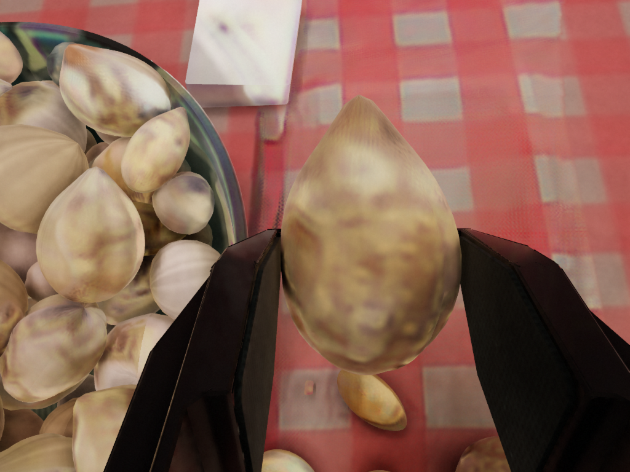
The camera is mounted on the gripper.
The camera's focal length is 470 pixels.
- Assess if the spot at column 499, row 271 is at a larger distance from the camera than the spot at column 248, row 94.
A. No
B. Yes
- A
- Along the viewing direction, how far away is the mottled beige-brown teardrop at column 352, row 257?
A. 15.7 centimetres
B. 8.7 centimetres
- B
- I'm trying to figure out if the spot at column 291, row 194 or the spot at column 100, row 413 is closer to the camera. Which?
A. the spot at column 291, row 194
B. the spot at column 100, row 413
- A
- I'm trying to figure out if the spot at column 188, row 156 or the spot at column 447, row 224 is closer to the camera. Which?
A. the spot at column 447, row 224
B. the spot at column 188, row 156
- A
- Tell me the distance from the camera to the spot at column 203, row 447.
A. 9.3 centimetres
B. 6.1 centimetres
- B
